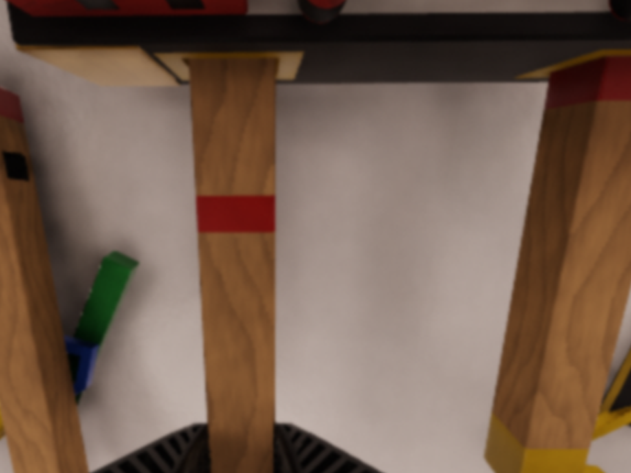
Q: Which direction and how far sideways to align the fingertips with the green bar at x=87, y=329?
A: Maybe 58 millimeters to the left.
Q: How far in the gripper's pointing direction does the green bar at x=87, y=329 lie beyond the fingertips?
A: Estimated 59 millimeters.
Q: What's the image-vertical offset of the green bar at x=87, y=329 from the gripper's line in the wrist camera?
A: Jog 2 millimeters up.
